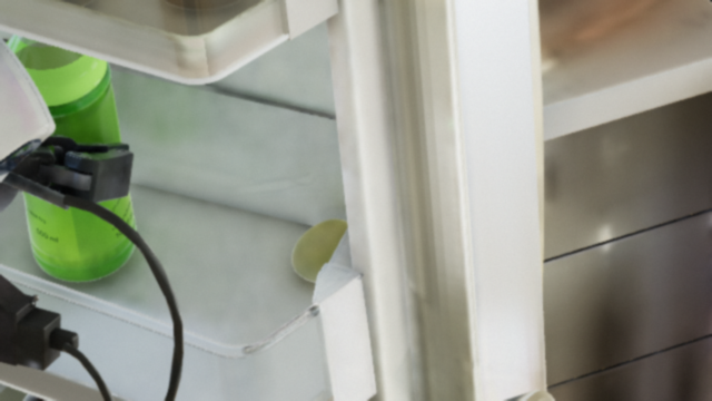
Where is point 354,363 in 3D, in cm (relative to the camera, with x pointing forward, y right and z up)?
(162.2, -0.1, -9.6)

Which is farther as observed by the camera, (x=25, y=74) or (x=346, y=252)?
(x=346, y=252)

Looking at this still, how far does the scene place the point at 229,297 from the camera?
1722mm

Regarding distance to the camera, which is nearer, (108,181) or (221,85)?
(108,181)

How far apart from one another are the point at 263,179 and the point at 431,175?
219 millimetres

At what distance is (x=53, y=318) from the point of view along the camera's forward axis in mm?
1536

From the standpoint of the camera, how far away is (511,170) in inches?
64.29

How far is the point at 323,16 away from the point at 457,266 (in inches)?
8.46

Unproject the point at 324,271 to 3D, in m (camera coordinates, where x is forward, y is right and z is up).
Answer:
(1.592, -0.018, -0.041)

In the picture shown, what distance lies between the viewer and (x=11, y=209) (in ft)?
5.910

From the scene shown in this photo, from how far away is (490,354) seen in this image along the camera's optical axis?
168.5 centimetres

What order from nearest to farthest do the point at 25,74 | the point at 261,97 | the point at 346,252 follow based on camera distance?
1. the point at 25,74
2. the point at 346,252
3. the point at 261,97

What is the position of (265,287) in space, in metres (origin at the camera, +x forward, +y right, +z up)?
(1.726, -0.057, -0.055)

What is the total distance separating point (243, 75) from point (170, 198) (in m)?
0.126

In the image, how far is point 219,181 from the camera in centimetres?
177.6

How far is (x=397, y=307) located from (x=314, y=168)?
135 mm

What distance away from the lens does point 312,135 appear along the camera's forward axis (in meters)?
1.713

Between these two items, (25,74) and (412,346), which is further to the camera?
(412,346)

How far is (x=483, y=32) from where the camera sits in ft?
5.045

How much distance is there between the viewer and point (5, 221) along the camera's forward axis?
1.793 meters

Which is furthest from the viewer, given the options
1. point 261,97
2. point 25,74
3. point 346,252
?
point 261,97

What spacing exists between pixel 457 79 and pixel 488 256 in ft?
0.518

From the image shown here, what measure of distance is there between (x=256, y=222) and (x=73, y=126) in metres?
0.168
